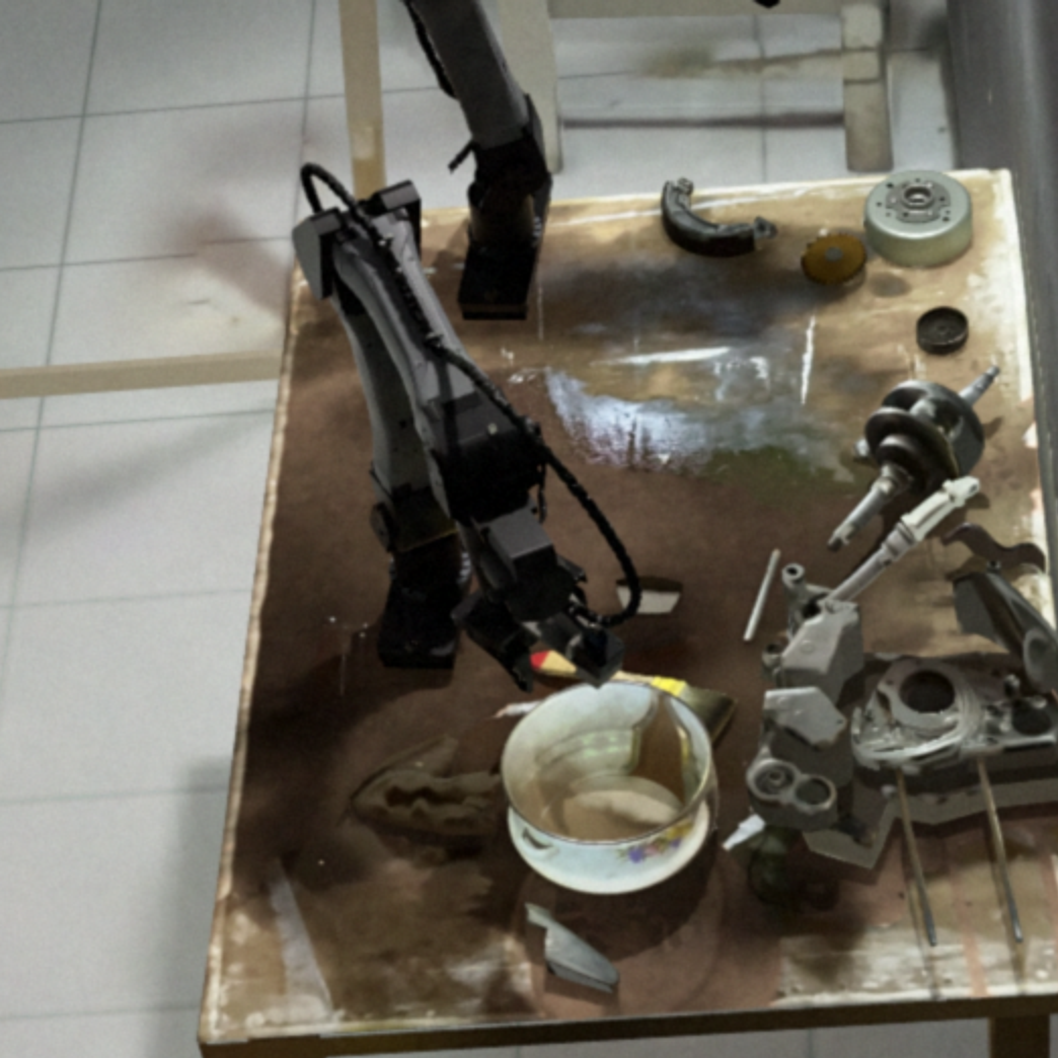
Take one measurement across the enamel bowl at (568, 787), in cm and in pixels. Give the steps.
True size: about 17.6 cm
Edges: (504, 803), (715, 770)
Size in the image = sqrt((715 - 504)^2 + (803 - 770)^2) = 214 px
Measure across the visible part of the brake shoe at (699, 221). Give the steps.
True size: about 10.9 cm
Edges: (660, 202), (755, 249)
Size in the image = sqrt((755 - 660)^2 + (249 - 202)^2) = 106 px
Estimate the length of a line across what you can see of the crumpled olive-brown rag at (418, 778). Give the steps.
True size: about 11.7 cm
Edges: (373, 769), (498, 795)
Size in the image = sqrt((498 - 373)^2 + (795 - 769)^2) = 128 px
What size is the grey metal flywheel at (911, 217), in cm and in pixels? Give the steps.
True size: about 10.6 cm
Edges: (863, 217), (972, 217)
Size in the image = 972 - 863 = 109 px
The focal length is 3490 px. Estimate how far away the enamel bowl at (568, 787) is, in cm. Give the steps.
Distance = focal length * true size / size in the image = 3490 * 17.6 / 214 = 287.0 cm
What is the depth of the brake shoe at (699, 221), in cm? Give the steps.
Distance = focal length * true size / size in the image = 3490 * 10.9 / 106 = 358.9 cm
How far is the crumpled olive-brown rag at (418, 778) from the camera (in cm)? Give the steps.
Distance = focal length * true size / size in the image = 3490 * 11.7 / 128 = 319.0 cm
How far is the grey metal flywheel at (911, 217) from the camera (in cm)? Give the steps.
Distance = focal length * true size / size in the image = 3490 * 10.6 / 109 = 339.4 cm
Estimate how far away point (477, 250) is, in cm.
343.1
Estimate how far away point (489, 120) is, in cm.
330.4
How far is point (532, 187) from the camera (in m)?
3.36
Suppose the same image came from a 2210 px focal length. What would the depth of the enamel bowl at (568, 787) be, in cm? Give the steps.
Distance = focal length * true size / size in the image = 2210 * 17.6 / 214 = 181.8 cm
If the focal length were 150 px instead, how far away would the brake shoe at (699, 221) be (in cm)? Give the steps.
Distance = focal length * true size / size in the image = 150 * 10.9 / 106 = 15.4 cm
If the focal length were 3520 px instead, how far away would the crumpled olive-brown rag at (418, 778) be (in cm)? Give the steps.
Distance = focal length * true size / size in the image = 3520 * 11.7 / 128 = 321.8 cm
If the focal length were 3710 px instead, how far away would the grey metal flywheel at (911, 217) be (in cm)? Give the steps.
Distance = focal length * true size / size in the image = 3710 * 10.6 / 109 = 360.8 cm
